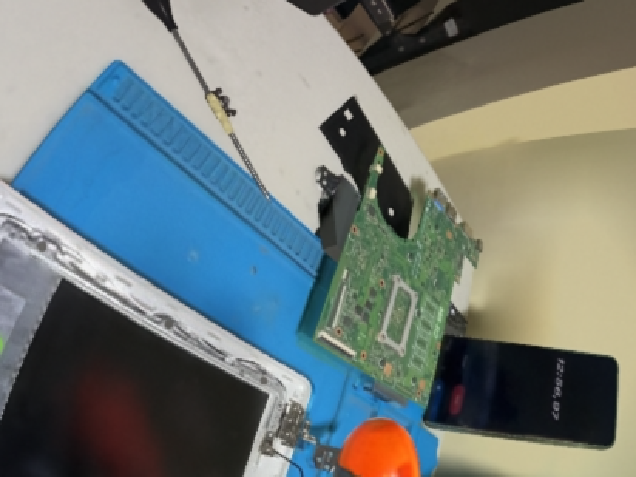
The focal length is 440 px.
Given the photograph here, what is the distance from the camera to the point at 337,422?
9.93 inches

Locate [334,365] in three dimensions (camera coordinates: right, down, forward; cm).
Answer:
(0.9, 7.7, 26.3)

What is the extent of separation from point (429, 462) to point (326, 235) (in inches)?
8.02

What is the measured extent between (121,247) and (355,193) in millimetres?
156

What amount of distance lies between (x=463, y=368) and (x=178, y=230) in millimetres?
240

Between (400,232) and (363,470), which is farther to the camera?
(400,232)

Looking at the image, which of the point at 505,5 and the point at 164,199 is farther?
the point at 505,5

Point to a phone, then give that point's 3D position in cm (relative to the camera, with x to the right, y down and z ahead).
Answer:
[525,395], at (15.9, 11.7, 29.7)

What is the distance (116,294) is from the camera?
177mm

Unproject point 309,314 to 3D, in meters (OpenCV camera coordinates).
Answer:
(-0.005, 0.044, 0.257)

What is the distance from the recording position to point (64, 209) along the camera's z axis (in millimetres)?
167

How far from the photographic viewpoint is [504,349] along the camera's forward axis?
323mm

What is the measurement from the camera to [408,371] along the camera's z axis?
0.919 feet

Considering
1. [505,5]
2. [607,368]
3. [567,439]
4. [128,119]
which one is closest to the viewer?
[128,119]

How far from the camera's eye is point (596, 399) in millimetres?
278

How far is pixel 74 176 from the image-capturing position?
0.568ft

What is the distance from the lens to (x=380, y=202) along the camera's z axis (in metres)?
0.329

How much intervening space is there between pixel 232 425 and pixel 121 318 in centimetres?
7.6

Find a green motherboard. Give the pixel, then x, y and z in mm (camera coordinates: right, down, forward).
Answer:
(391, 341), at (45, 64, 266)
